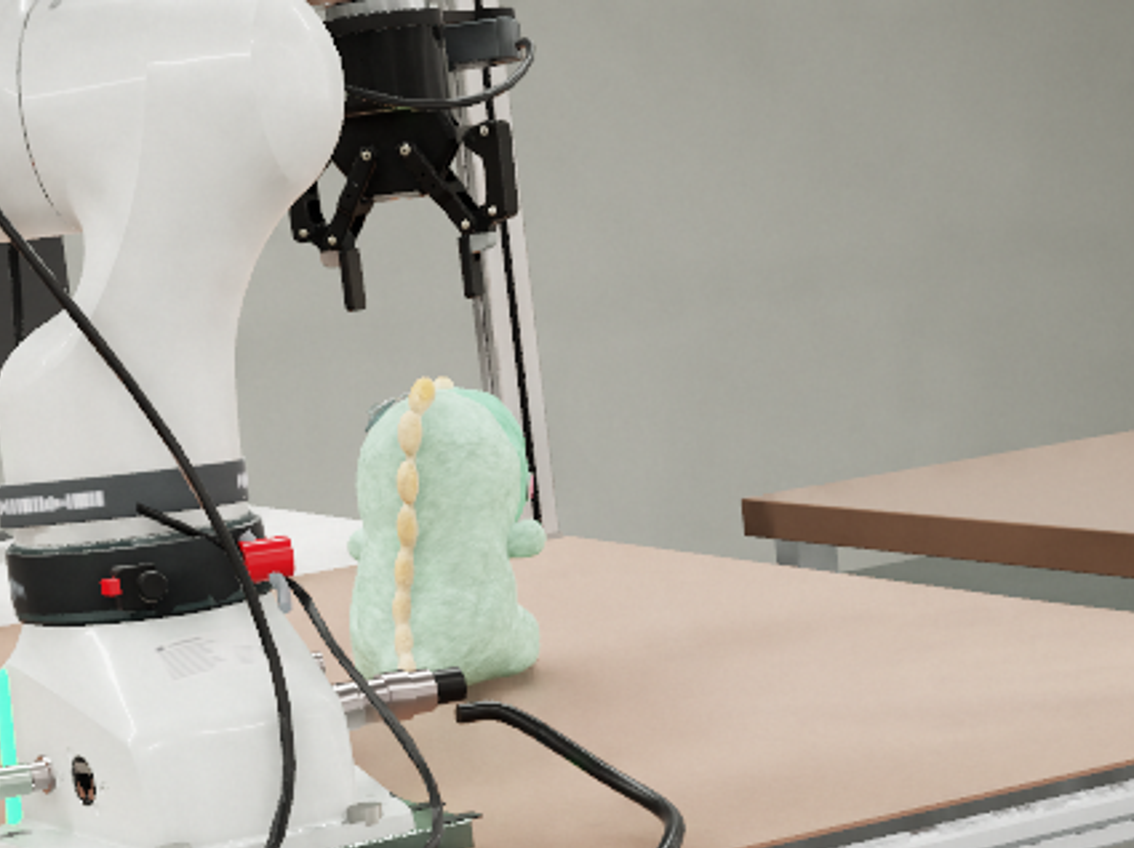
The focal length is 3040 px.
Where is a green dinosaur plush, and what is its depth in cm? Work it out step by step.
Pixel: (457, 468)
Edge pixels: (363, 525), (544, 535)
Span in pixels = sqrt((544 - 363)^2 + (535 - 525)^2) = 181 px
Real span: about 11.3 cm
Depth = focal length * real span / span in pixels = 3040 * 11.3 / 181 = 189.8 cm
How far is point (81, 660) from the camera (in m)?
1.37
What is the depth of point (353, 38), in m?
1.81
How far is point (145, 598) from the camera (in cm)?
135.7
